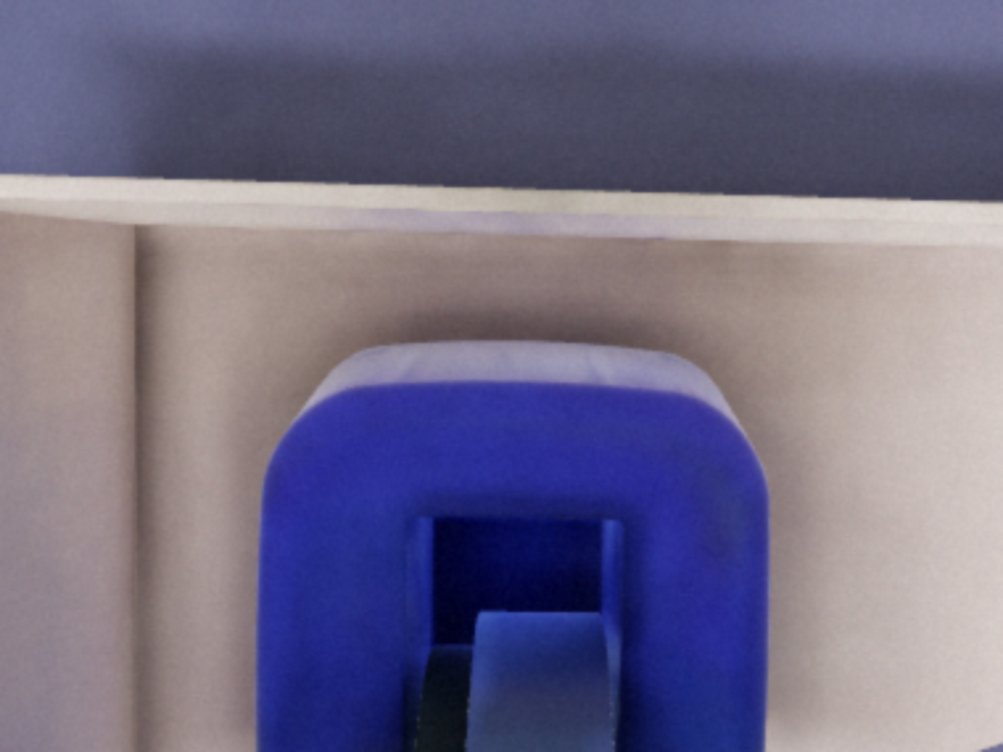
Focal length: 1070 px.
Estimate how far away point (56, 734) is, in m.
0.13
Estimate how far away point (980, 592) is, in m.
0.16
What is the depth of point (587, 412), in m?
0.10
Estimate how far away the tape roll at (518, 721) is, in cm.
9.9
